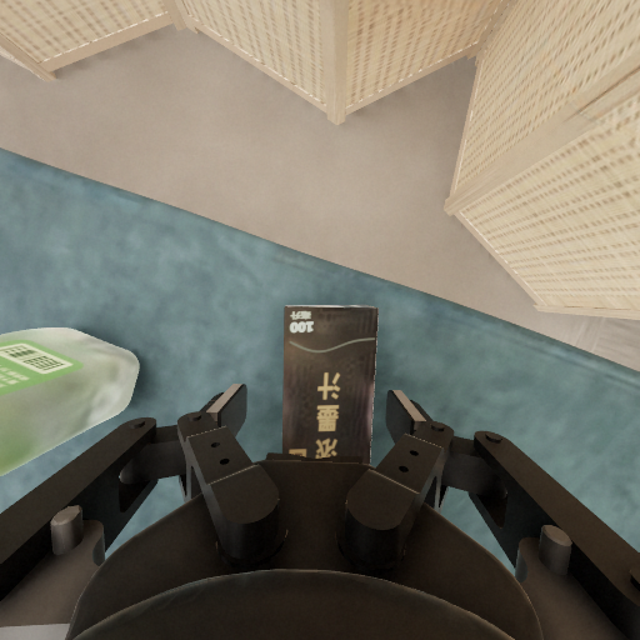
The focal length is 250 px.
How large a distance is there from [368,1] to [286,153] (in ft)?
1.325

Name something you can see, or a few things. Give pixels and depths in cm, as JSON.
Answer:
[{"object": "black box", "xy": [330, 354], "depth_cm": 12.9}]

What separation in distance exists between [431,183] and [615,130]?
1.653 feet

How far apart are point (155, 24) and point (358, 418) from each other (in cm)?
127.5

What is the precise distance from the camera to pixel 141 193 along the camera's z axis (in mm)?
870

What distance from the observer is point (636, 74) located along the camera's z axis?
0.329 meters

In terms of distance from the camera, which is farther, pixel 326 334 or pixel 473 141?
pixel 473 141

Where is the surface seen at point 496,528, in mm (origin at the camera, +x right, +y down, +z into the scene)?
(56, 66, 80)

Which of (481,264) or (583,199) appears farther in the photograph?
(481,264)

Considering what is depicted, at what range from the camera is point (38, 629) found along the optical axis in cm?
4.4

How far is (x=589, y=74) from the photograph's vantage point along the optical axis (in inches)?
15.71

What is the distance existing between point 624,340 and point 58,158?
2088 millimetres

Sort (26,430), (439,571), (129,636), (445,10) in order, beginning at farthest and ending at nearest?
(445,10), (26,430), (439,571), (129,636)

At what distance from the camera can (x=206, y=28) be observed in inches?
30.09

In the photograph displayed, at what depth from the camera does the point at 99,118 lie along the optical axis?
0.845m

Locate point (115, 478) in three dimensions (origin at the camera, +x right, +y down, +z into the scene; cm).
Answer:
(-6.0, 4.7, 7.4)

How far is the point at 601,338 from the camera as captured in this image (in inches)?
35.69

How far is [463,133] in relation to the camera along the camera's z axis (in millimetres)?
813
